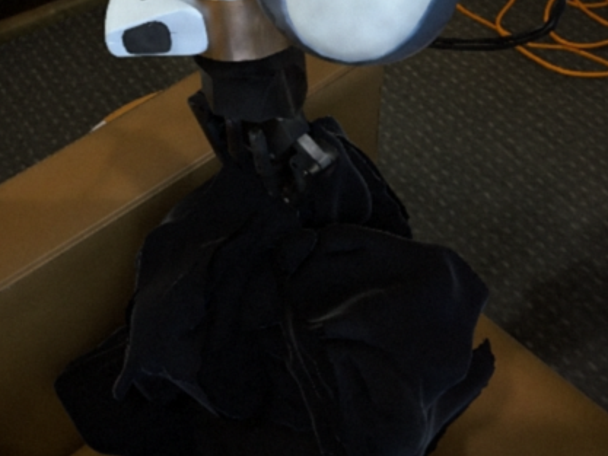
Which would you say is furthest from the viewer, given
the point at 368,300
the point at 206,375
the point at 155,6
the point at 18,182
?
the point at 18,182

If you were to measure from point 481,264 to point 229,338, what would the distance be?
102.1 cm

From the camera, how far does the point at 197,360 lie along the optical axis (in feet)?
2.383

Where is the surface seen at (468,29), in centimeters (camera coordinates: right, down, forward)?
(34.6, -41.7, 211.5)

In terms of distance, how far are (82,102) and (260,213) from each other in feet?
4.365

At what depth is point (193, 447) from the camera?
86.4cm

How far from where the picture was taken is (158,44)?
0.614 meters

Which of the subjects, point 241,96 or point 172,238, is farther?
point 172,238

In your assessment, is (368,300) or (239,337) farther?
(239,337)

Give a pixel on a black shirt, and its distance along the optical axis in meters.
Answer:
(350, 405), 0.654 meters

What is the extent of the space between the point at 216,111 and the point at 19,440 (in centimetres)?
42.7

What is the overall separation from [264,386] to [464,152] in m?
1.176

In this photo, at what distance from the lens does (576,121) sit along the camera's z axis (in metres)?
1.923

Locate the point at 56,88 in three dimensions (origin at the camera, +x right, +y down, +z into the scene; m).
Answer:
(-0.506, -0.286, 2.003)

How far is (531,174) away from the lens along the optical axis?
6.007 ft

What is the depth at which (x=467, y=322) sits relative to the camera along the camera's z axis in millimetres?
759

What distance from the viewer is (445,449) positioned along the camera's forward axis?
2.993 ft

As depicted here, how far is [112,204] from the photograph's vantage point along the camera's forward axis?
2.735 feet
